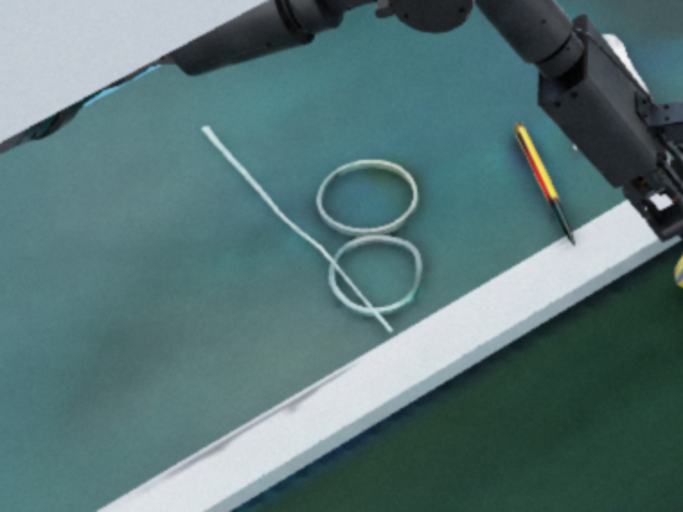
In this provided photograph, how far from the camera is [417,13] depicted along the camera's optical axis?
1.593m

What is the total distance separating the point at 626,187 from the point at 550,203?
162 millimetres

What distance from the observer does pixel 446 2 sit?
1583 mm

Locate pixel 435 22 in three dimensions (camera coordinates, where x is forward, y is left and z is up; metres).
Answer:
(1.595, -0.065, 0.161)

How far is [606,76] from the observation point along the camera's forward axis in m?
1.708

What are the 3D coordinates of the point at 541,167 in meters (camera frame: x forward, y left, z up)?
(1.902, -0.165, 0.072)

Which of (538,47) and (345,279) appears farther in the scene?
(345,279)

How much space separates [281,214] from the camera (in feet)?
6.283

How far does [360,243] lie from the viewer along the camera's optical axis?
1885mm

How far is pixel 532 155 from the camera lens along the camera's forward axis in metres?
1.912

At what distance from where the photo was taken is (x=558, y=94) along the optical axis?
1682mm

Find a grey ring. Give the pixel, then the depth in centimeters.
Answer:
(394, 167), 192.8 centimeters

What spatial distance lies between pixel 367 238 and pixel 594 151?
25.2 centimetres

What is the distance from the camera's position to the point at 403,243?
1.876 metres

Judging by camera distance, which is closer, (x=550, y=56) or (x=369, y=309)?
(x=550, y=56)

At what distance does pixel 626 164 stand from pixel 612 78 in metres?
0.065

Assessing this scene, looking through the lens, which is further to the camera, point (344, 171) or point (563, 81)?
point (344, 171)

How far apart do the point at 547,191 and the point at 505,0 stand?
0.267 meters
